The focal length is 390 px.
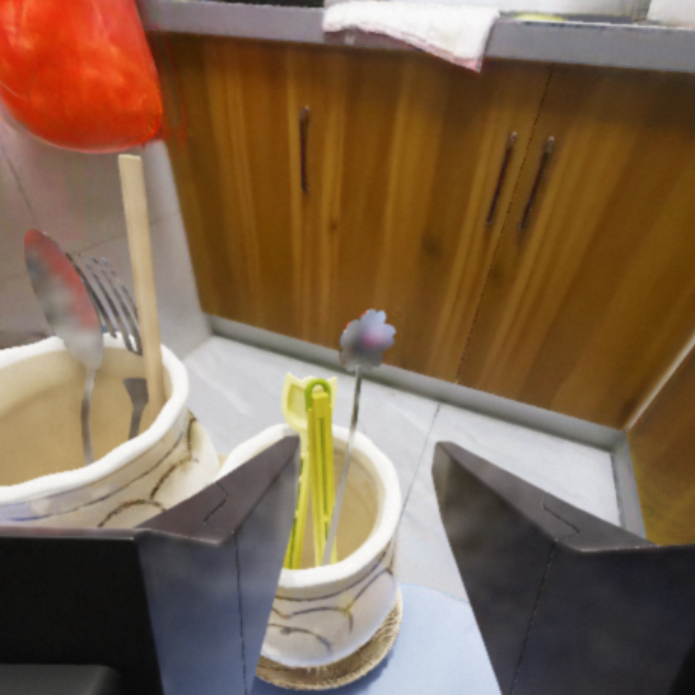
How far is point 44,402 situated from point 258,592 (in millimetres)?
157

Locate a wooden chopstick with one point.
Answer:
[137, 256]

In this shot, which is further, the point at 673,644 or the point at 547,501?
the point at 547,501

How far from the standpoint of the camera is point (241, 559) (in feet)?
0.18

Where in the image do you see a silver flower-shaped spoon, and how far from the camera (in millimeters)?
(365, 332), 171 millimeters

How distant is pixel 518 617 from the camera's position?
0.200 feet

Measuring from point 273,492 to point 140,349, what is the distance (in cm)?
12.3

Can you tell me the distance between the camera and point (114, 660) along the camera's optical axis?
34 mm

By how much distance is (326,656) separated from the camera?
143 mm

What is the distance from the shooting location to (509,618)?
0.06 meters

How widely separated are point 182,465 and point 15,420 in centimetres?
7.9

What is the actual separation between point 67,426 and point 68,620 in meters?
0.19

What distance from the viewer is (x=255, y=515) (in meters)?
0.06

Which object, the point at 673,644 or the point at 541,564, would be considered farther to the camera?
the point at 541,564

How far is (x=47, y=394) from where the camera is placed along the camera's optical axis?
16.8 centimetres

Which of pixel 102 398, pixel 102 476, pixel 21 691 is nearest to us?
pixel 21 691

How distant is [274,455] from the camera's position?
86mm

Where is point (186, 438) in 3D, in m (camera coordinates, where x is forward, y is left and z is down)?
(0.153, 0.064, 0.038)

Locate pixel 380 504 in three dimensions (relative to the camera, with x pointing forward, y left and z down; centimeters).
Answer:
(15.3, -1.3, 6.6)
